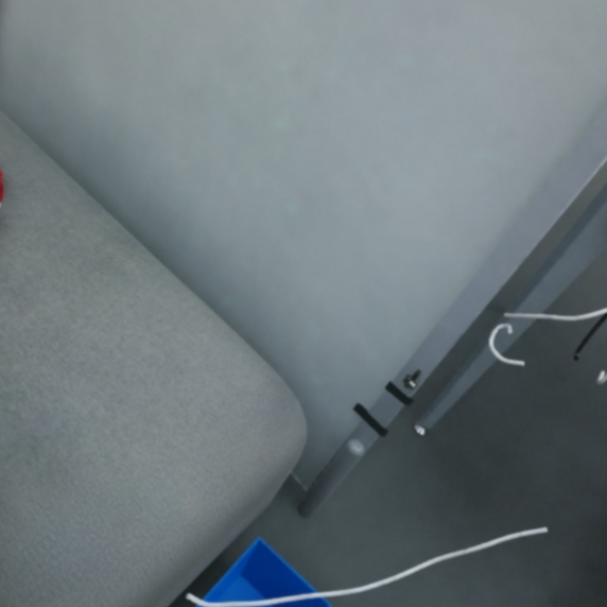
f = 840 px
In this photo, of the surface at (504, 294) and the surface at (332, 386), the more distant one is the surface at (504, 294).
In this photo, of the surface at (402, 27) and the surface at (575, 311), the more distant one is the surface at (575, 311).
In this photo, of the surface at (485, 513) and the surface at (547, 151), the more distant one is the surface at (485, 513).
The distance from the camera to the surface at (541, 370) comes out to 212 centimetres.
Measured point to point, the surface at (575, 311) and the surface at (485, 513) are 79 centimetres apart.
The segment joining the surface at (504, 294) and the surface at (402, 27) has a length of 127 centimetres.
